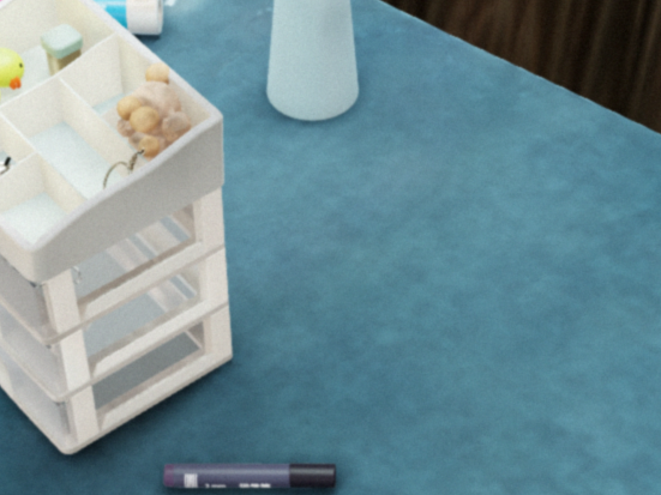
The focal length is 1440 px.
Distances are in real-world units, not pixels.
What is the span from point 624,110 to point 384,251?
772 millimetres

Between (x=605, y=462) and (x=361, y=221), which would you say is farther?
(x=361, y=221)

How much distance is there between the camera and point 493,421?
3.481ft

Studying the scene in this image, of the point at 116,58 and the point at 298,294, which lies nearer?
the point at 116,58

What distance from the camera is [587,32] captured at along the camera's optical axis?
178.2 centimetres

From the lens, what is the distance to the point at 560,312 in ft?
3.723

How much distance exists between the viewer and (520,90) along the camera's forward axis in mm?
1322

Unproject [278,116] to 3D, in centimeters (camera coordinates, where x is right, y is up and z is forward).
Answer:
(-4.6, 11.8, 129.6)

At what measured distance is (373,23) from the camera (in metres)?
1.392

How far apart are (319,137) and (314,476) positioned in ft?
1.225

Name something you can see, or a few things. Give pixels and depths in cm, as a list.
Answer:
- pale blue container (323, 32): 123.2 cm
- dark marker (236, 472): 100.8 cm

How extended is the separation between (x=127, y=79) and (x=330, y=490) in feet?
1.059

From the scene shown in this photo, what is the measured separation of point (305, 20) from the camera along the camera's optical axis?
122.3 centimetres

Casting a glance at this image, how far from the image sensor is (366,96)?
1.316 m

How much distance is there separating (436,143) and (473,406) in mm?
292

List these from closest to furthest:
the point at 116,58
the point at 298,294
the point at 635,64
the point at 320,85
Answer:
the point at 116,58 < the point at 298,294 < the point at 320,85 < the point at 635,64

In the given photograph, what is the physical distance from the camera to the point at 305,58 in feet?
4.094

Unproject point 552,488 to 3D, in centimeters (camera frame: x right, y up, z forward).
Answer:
(15.7, -17.0, 102.0)
